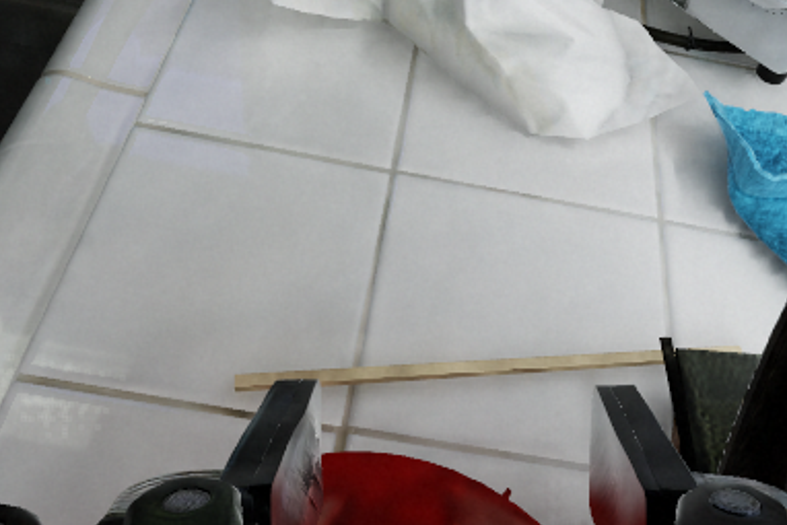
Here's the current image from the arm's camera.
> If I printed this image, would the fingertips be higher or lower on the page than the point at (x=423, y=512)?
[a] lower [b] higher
b
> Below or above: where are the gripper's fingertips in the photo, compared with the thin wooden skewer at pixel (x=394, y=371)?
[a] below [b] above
a
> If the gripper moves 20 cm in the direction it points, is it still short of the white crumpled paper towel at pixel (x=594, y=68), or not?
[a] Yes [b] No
a
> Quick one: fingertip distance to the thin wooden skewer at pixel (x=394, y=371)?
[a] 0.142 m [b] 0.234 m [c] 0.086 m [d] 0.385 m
a
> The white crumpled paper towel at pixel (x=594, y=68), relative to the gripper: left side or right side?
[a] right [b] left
a
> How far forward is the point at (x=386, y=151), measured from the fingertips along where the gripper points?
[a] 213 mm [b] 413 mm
a
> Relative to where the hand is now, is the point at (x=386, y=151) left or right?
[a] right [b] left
b
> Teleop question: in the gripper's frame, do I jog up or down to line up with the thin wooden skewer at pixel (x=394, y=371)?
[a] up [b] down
b
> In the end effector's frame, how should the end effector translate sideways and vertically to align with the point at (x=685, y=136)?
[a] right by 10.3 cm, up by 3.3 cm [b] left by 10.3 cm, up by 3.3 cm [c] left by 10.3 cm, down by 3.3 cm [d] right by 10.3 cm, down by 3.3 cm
a
